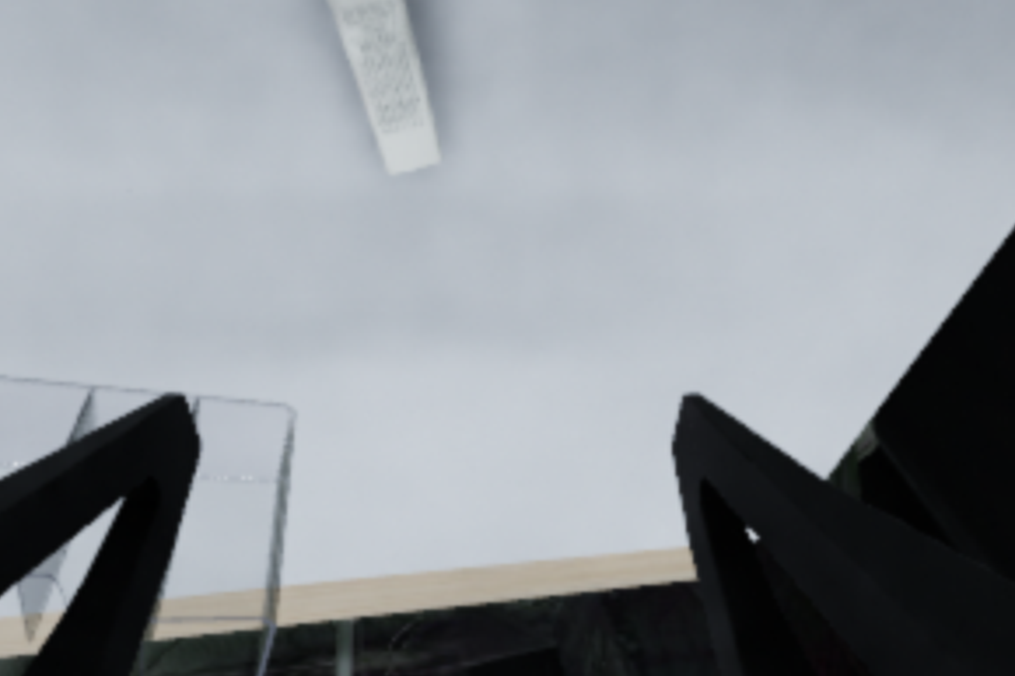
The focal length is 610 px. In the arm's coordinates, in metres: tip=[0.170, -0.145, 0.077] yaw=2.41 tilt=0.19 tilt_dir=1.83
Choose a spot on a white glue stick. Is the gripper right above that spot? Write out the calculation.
White glue stick: at (400, 78)
Where the gripper would land: (401, 154)
Offset right in the picture ≈ 0.002 m
Offset up in the picture ≈ 0.025 m
Picture right, in the arm's axes = (cos(yaw), sin(yaw)) = (cos(2.41), sin(2.41)) = (-0.744, 0.668)
Picture up, in the arm's axes = (-sin(yaw), cos(yaw)) = (-0.668, -0.744)
Move = offset right × picture right + offset up × picture up = 0.002 × (-0.744, 0.668) + 0.025 × (-0.668, -0.744) = (-0.018, -0.017) m
New position = tip + move = (0.170, -0.145) + (-0.018, -0.017) = (0.152, -0.162) m
Length of the move = √((-0.018)² + (-0.017)²) = 0.025 m
Lined up (within 0.02 m)? 0.025 ≥ 0.02, so no
